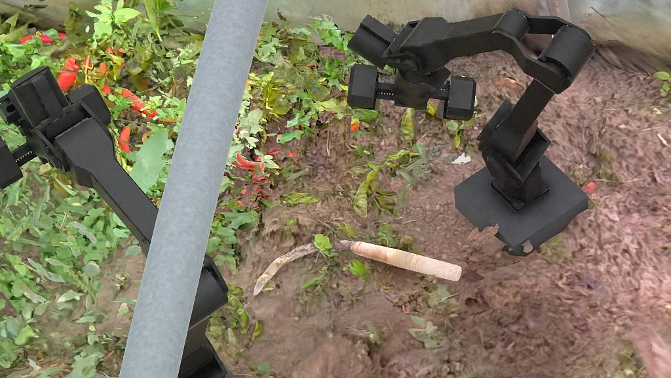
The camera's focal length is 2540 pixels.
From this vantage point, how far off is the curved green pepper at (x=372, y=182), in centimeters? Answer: 381
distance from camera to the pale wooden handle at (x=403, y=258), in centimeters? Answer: 371
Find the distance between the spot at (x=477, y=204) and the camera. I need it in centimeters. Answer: 373
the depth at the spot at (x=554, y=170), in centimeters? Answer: 375
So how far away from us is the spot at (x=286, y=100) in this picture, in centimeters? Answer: 383
